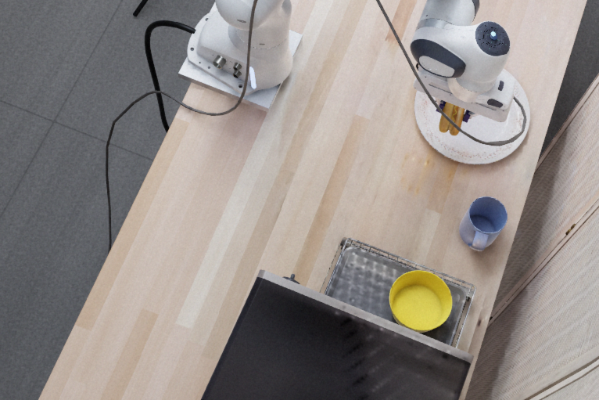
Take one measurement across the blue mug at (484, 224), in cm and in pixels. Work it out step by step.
Real size ≈ 8.0 cm
Edge pixels: (466, 211), (498, 234)
Size in the image = √((498 - 466)² + (234 - 211)²) = 39 px
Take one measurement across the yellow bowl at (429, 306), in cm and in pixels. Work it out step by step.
Real size ≈ 12.3 cm
Edge pixels: (392, 314), (447, 286)
Size in the image = √((447 - 392)² + (314 - 286)²) = 62 px
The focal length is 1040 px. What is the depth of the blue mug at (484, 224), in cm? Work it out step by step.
Distance = focal length × real size / size in the image = 1040 × 8.0 / 39 = 213.3 cm
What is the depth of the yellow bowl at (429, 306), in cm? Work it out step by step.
Distance = focal length × real size / size in the image = 1040 × 12.3 / 62 = 206.3 cm
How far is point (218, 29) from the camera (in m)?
2.151
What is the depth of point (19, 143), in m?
2.925
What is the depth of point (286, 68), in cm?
221.7
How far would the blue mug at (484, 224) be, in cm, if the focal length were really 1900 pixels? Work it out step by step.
Distance = focal length × real size / size in the image = 1900 × 8.0 / 39 = 389.7 cm
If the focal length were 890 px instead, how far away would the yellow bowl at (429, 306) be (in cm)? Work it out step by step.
Distance = focal length × real size / size in the image = 890 × 12.3 / 62 = 176.6 cm
